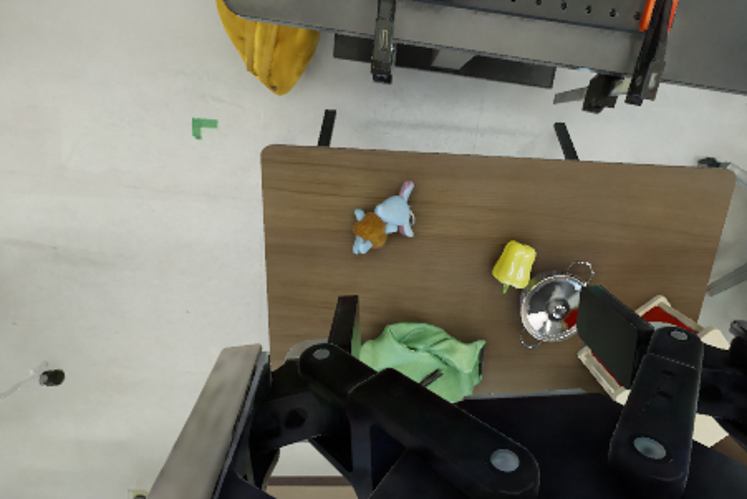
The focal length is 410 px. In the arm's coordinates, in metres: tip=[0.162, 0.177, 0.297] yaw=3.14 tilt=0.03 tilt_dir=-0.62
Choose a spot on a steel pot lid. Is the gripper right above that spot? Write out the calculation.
Steel pot lid: pixel (554, 324)
Where the gripper would land: (416, 179)
Offset right in the image ~ 0.184 m
Offset up in the image ~ -0.199 m
Image right, in the arm's axes = (cos(yaw), sin(yaw)) = (cos(3.14), sin(3.14)) = (-1.000, 0.002)
Image up, in the arm's axes = (-sin(yaw), cos(yaw)) = (-0.002, -1.000)
Move = offset right * image right + offset up * image up = 0.184 * (-1.000, 0.002) + (-0.199) * (-0.002, -1.000) = (-0.184, 0.199) m
New position = tip + move = (0.162, 0.177) + (-0.184, 0.199) = (-0.022, 0.376) m
Distance to move = sqrt((-0.184)**2 + 0.199**2) = 0.271 m
Lined up (within 0.02 m)? 0.271 >= 0.02, so no
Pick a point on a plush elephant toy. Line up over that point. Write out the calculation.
Plush elephant toy: pixel (373, 226)
Where the gripper would land: (416, 179)
Offset right in the image ~ -0.057 m
Offset up in the image ~ -0.054 m
Image right, in the arm's axes = (cos(yaw), sin(yaw)) = (cos(3.14), sin(3.14)) = (-1.000, 0.002)
Image up, in the arm's axes = (-sin(yaw), cos(yaw)) = (-0.002, -1.000)
Move = offset right * image right + offset up * image up = -0.057 * (-1.000, 0.002) + (-0.054) * (-0.002, -1.000) = (0.057, 0.054) m
New position = tip + move = (0.162, 0.177) + (0.057, 0.054) = (0.219, 0.231) m
Distance to move = sqrt(0.057**2 + 0.054**2) = 0.079 m
Lined up before moving (within 0.02 m)? 0.079 >= 0.02, so no
